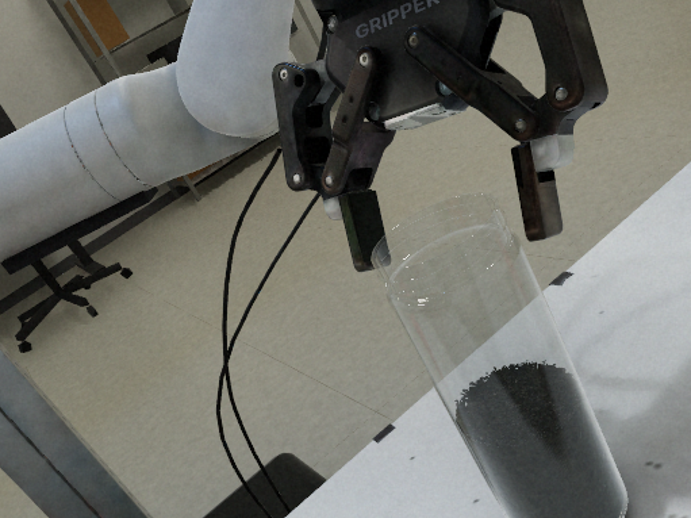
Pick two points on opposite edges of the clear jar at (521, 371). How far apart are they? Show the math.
Physical size: about 6.2 cm
Endpoints: (446, 409), (566, 349)
Size in the image = sqrt((566 - 446)^2 + (409 - 349)^2) = 134 px
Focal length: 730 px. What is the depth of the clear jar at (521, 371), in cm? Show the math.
Distance from the camera = focal length * physical size / size in the image = 730 * 6.2 / 134 = 33.8 cm
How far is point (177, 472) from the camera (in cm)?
179.1
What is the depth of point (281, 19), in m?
0.56
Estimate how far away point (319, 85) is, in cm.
34.0
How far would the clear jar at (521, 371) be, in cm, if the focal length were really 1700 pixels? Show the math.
Distance from the camera = focal length * physical size / size in the image = 1700 * 6.2 / 134 = 78.7 cm
